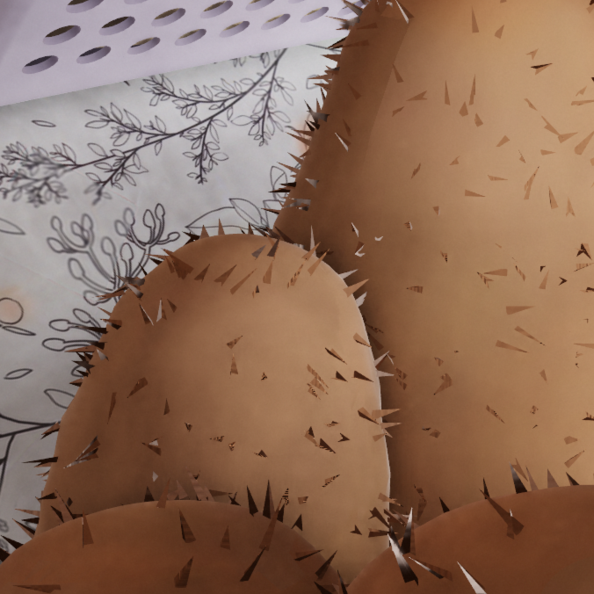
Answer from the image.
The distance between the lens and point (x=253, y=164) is 0.32 metres.
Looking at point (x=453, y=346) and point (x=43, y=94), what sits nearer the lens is point (x=453, y=346).
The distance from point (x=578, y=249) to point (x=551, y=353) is 0.01 metres.
